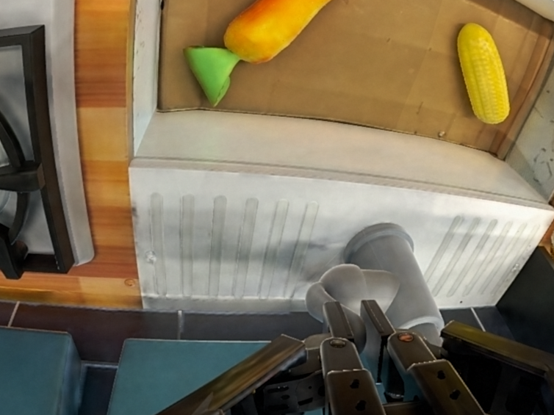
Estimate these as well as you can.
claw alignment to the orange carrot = left 3.7 centimeters, up 15.8 centimeters
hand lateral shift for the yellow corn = right 11.6 centimeters
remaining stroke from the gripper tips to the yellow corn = 11.1 centimeters
